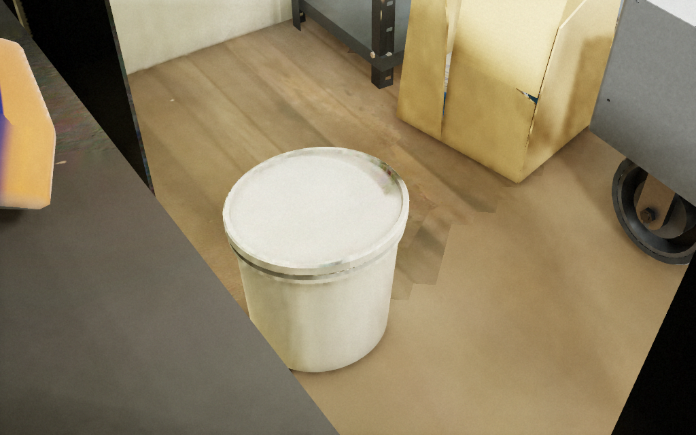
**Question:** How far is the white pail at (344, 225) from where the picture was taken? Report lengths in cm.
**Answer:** 85.4 cm

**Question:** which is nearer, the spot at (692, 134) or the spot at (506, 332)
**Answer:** The spot at (692, 134)

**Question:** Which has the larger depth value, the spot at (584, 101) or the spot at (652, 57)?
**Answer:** The spot at (584, 101)

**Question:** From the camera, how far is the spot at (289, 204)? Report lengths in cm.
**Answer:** 87.7 cm

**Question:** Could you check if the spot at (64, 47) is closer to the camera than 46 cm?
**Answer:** No

